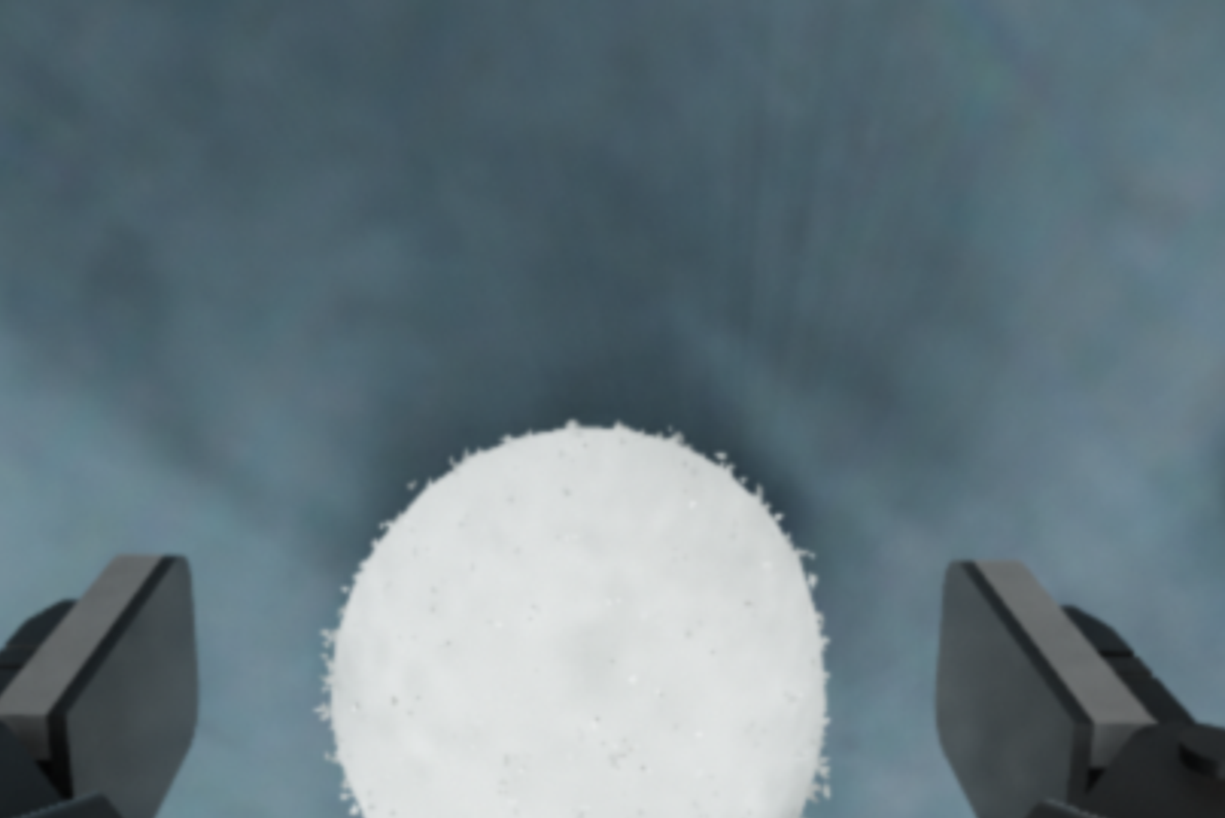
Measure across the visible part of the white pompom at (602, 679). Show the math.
Actual span ≈ 5.4 cm
Edge pixels: (322, 679), (822, 679)
Apparent span = 822 - 322 = 500 px
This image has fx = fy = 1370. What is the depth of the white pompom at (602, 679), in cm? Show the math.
Depth = focal length · actual span / apparent span = 1370 · 5.4 / 500 = 14.8 cm
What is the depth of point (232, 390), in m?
0.18
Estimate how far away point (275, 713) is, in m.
0.19
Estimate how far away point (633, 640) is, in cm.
13.4
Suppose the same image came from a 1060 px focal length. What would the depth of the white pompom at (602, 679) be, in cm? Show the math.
Depth = focal length · actual span / apparent span = 1060 · 5.4 / 500 = 11.4 cm
